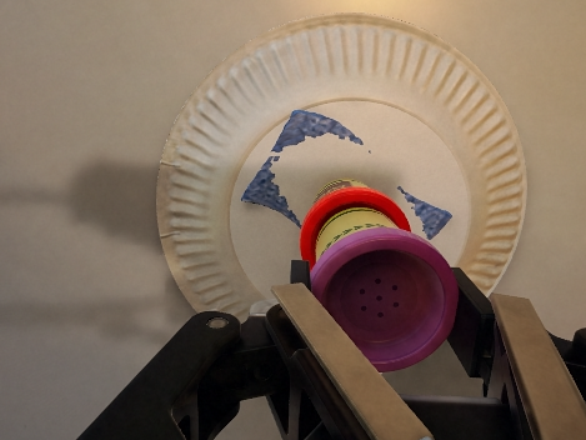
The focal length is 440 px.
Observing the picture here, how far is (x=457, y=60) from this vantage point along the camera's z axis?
0.24 m

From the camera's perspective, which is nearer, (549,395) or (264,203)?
(549,395)

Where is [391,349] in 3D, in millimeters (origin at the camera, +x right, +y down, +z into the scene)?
(35, 46, 155)

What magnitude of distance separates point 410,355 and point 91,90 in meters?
0.22

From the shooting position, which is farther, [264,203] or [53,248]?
[53,248]

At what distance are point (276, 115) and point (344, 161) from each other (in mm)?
45

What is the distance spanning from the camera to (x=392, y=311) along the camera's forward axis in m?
0.15

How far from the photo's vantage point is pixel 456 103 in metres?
0.24

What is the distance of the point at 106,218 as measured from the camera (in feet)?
0.90

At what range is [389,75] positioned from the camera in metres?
0.23

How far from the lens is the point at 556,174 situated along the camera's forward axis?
0.26 metres

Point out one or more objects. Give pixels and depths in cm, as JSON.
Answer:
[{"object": "white paper plate", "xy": [351, 63], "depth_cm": 23.6}]

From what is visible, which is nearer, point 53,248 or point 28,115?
point 28,115

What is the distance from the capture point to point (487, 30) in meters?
0.24

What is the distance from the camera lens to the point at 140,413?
0.268 feet

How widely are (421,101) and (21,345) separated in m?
0.31

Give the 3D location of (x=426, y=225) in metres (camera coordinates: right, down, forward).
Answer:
(0.077, 0.003, 0.253)

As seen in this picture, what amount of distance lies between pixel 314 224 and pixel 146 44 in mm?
143
